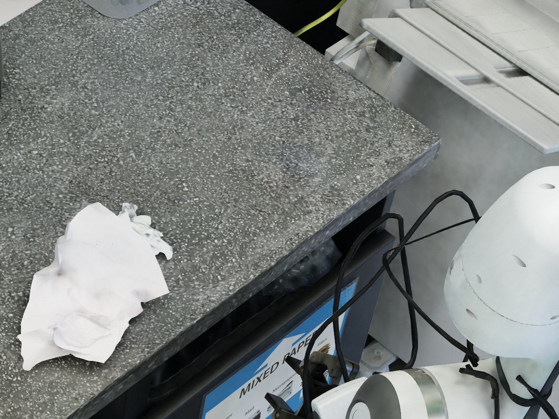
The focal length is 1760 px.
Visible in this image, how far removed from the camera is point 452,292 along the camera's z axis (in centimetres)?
149.3

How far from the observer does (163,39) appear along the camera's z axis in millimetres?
2185

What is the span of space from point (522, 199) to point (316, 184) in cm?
66.0

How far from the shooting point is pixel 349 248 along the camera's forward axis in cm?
231.2

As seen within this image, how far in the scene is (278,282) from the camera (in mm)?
2215

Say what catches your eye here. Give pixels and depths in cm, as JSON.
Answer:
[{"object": "white crumpled paper", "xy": [62, 293], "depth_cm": 185.1}]

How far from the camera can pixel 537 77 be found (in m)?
2.252

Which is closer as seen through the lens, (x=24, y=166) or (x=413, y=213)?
(x=24, y=166)

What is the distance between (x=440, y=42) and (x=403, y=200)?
0.578m

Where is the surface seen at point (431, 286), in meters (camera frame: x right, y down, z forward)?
(0.243, 0.124, 2.812)

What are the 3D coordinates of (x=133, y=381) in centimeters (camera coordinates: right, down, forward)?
(-15.2, 18.0, 184.7)

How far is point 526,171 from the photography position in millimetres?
2544

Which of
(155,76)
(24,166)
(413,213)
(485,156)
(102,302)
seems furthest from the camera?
(413,213)

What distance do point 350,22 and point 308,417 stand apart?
1.012 metres

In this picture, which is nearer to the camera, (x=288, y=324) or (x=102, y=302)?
(x=102, y=302)

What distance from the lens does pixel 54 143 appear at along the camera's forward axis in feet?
6.666

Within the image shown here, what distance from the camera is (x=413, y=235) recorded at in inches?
109.51

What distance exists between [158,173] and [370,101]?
30.2 centimetres
